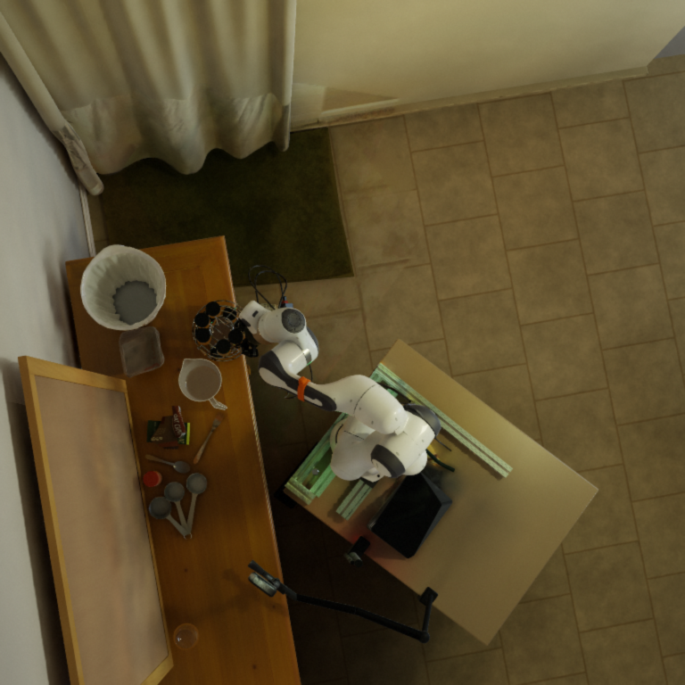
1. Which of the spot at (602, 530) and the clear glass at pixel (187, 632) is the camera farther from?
the spot at (602, 530)
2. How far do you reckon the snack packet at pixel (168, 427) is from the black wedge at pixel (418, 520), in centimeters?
about 83 cm
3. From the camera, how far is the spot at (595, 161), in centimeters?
about 480 cm
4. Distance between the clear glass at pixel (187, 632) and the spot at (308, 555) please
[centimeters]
about 98 cm
